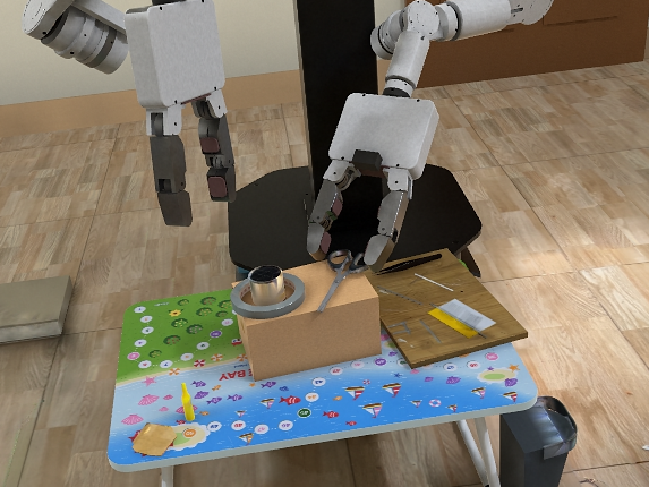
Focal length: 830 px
How far is the wooden board located at (419, 341) from me, looking through this camera? Answer: Approximately 4.2 feet.
Give an estimate of the distance between the carton located at (281, 353) and the wooden board located at (419, 341). Answer: Approximately 0.7 feet.
What distance separates the carton located at (281, 353) from the camera? Answer: Approximately 4.1 feet.
Given the point at (266, 248) and the point at (600, 223), return the one closer to the camera. Answer: The point at (266, 248).
does the point at (36, 373) sit further than 4 feet away from the lens
Return a boolean. Answer: True
I want to know how far the point at (70, 329) is from the point at (600, 223). Answer: Approximately 4.4 feet.
Of the point at (580, 338) and the point at (557, 255), which is a longer way from the camera? Answer: The point at (557, 255).
The point at (70, 329) is how far from the camera? Answer: Approximately 6.3 feet.
